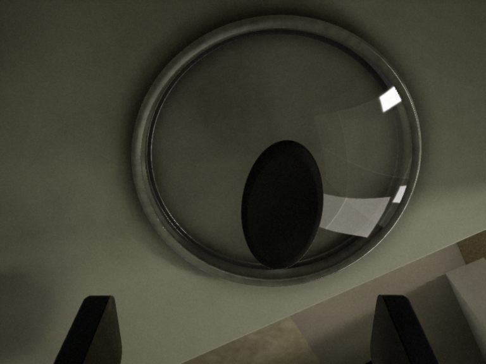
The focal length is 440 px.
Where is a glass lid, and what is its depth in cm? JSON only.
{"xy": [305, 181], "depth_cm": 18.6}
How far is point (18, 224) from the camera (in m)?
0.257
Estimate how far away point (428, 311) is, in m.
1.436
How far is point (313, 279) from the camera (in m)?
0.259
